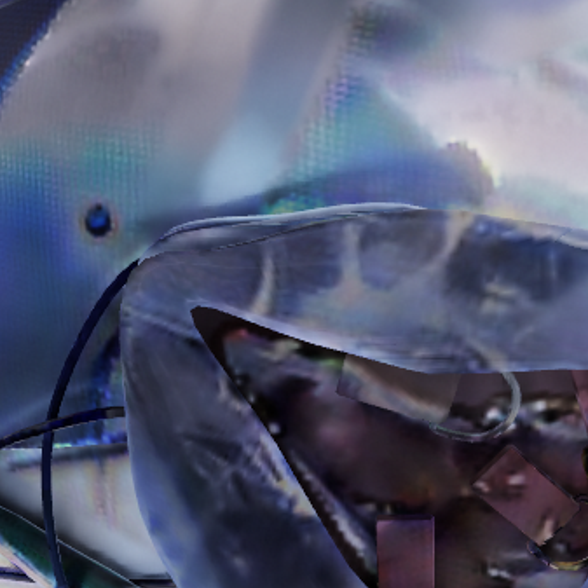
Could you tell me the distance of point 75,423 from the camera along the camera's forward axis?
0.573 ft

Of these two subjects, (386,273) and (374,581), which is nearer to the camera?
(386,273)

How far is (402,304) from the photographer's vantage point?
0.430 feet

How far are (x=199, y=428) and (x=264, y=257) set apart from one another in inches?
1.85

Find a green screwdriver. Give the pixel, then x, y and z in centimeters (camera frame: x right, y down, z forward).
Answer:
[4, 538], at (-10.7, 8.7, 19.5)

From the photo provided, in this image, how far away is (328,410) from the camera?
160mm

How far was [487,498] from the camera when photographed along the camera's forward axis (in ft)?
0.497

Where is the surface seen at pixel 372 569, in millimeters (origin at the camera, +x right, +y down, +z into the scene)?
(20, 80, 165)

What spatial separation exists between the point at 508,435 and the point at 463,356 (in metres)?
0.038

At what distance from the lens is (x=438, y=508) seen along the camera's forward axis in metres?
0.159

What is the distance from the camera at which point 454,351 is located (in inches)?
5.12

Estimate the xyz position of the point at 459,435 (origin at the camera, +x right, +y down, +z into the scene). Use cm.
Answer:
(4.2, 3.7, 15.1)

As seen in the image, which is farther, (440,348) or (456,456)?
(456,456)

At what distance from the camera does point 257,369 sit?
162mm

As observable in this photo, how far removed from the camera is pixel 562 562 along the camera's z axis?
153 mm

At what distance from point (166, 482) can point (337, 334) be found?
58 millimetres

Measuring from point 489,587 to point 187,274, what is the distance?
122 mm
